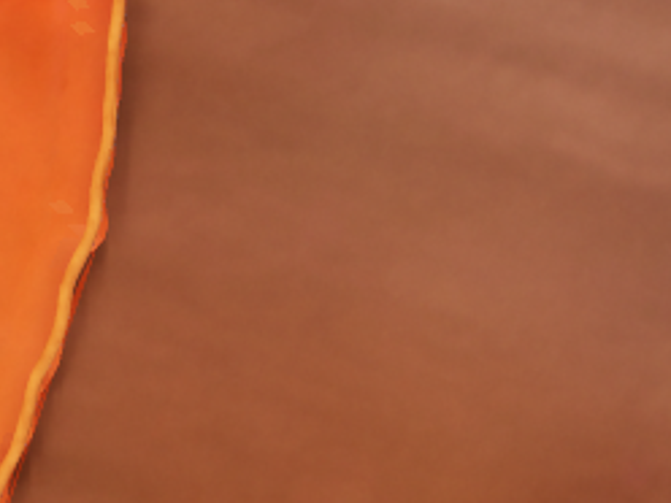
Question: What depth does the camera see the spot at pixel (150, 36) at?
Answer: 18 centimetres

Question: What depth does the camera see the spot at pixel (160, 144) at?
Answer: 18 centimetres

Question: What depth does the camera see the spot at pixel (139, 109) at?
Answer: 18 centimetres

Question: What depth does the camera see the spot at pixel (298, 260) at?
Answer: 18 centimetres

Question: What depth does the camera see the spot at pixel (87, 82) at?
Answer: 18 centimetres

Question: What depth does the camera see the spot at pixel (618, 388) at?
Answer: 17 centimetres

